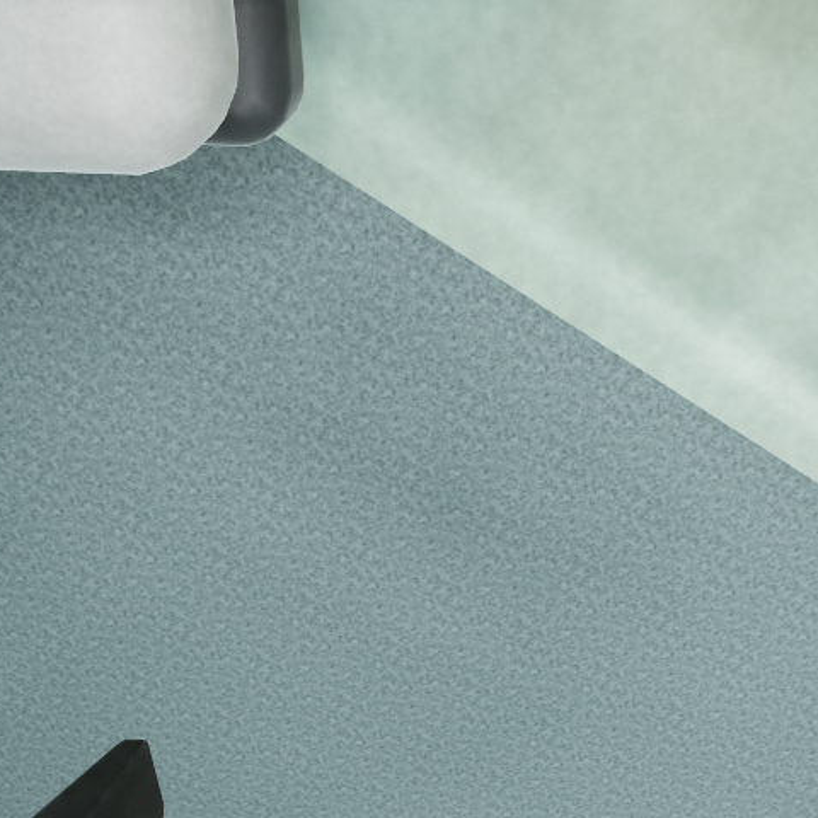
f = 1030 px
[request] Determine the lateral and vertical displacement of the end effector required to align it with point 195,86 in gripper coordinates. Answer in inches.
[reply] The in-plane displacement from the gripper axis to point 195,86 amounts to 4.3 inches to the left and 1.1 inches up.
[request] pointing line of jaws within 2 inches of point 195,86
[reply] No
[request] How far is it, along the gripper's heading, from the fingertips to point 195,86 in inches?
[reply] 10.6 inches forward.
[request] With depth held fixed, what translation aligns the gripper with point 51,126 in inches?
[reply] Just 6.1 inches to the left and 0.7 inches up.
